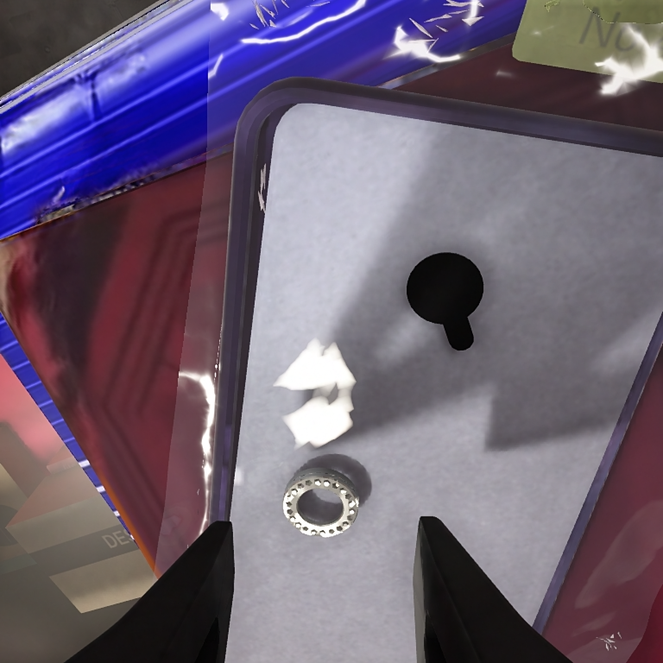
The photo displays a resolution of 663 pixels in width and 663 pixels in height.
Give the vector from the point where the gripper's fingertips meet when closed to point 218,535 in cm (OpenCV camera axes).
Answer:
(-1.6, -0.5, -1.0)

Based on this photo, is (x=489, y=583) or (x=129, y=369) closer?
(x=489, y=583)

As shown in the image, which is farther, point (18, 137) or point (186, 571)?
point (18, 137)

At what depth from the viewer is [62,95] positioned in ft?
0.468

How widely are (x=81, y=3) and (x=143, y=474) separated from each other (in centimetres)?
123.8

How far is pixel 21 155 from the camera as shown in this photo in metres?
0.149

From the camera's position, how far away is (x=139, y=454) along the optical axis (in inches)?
5.74

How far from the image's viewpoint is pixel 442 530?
101 millimetres

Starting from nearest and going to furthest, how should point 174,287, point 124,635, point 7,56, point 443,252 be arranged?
point 124,635 → point 443,252 → point 174,287 → point 7,56

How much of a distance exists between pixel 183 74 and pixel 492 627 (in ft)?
0.385

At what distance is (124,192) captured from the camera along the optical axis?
0.399ft

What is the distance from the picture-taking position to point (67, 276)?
5.08 inches

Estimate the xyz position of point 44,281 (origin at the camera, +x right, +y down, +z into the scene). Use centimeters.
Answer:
(-5.6, -1.0, 13.0)

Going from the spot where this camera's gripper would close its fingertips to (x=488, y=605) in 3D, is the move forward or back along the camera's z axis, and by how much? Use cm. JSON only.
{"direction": "back", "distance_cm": 3.4}

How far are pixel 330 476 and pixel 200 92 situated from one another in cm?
8.2

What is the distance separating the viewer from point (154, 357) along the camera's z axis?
0.443 feet

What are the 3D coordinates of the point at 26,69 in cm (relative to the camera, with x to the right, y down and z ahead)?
(-55.5, -47.6, 121.8)

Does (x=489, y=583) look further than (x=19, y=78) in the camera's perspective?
No

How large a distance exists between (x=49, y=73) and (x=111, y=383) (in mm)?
72

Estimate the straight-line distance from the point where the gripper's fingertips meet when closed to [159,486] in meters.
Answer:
0.052

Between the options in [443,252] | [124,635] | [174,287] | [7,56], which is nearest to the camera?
[124,635]

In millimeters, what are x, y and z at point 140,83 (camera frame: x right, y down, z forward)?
(-40, -52, 140)

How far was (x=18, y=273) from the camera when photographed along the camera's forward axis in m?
0.130

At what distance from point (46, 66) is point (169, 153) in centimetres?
125.0

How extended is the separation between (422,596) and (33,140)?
0.405ft

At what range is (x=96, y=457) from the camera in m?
0.147

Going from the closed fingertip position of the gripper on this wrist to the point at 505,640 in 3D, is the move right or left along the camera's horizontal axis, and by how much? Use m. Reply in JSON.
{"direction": "right", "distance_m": 0.020}
